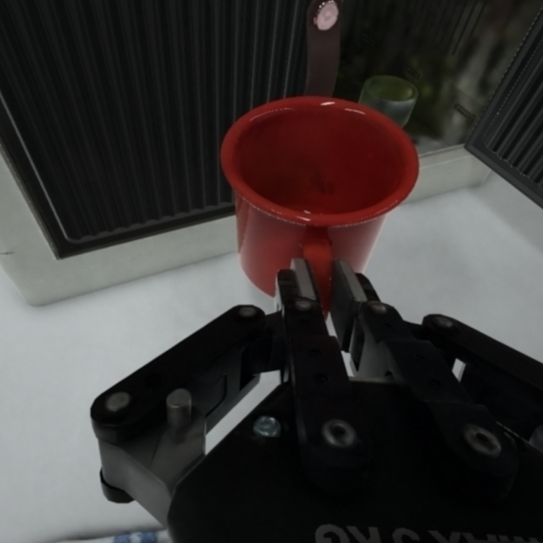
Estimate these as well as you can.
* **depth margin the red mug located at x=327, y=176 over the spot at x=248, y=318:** 126 mm.
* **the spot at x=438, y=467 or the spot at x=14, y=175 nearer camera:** The spot at x=438, y=467.
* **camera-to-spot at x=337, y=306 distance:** 154 mm.
